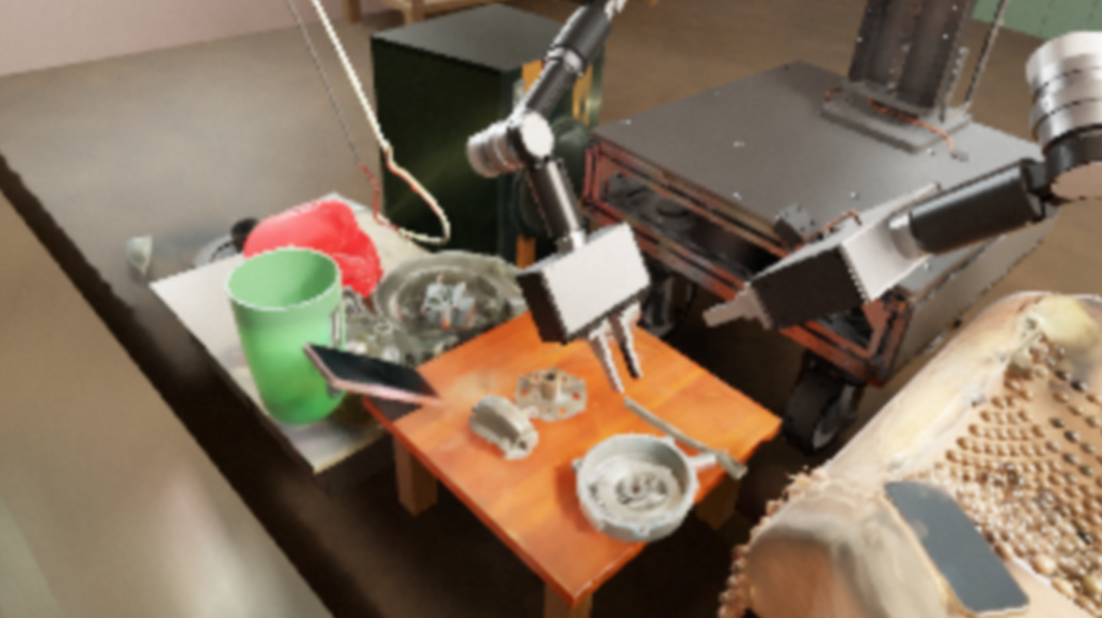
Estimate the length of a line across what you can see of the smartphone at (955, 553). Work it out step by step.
True span: about 12.0 cm
Edge pixels: (901, 481), (1003, 617)
Span in the image = sqrt((1003 - 901)^2 + (617 - 481)^2) = 170 px
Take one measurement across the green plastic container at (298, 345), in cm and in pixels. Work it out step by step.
True span: about 21.5 cm
Edge pixels: (275, 250), (317, 421)
Span in the image = sqrt((317 - 275)^2 + (421 - 250)^2) = 176 px
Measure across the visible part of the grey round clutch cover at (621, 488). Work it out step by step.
True span: about 12.2 cm
Edge pixels: (576, 488), (695, 488)
Span in the image = 695 - 576 = 119 px
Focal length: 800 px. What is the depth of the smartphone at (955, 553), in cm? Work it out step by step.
Depth = focal length * true span / span in the image = 800 * 12.0 / 170 = 56.5 cm
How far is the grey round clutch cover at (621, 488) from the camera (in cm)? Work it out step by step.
Depth = focal length * true span / span in the image = 800 * 12.2 / 119 = 82.0 cm
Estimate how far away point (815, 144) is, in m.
1.148
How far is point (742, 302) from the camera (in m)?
0.638
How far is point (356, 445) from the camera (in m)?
0.967
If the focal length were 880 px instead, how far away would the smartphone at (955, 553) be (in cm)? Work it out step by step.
Depth = focal length * true span / span in the image = 880 * 12.0 / 170 = 62.1 cm
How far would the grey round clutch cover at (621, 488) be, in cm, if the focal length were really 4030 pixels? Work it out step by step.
Depth = focal length * true span / span in the image = 4030 * 12.2 / 119 = 413.2 cm
